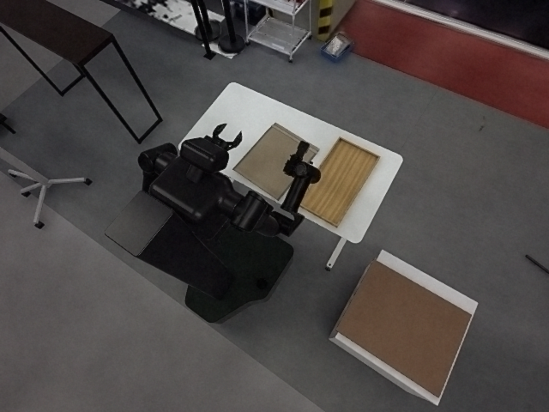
Query: Give the depth of the rack at column 287, row 7 relative to the camera.
Result: 2.84 metres.
Query: Give the depth of the wooden tray at column 330, row 198 relative to the camera.
Result: 1.70 metres.
Query: Give the depth of pixel column 217, row 271 relative to the camera.
Result: 1.64 metres.
Query: Give the depth of the white box at column 402, row 270 relative to the camera.
Result: 1.86 metres.
Query: Give the depth of pixel column 241, row 263 relative to the camera.
Result: 2.06 metres.
Query: Give the depth of pixel column 441, row 226 relative to the camera.
Result: 2.42 metres.
Query: Check which of pixel column 92, row 367 and the brown board at column 385, row 326 is farther from the camera.
Result: Pixel column 92, row 367.
Query: What's the distance to pixel column 160, row 342 from the camera position?
Result: 2.21 metres.
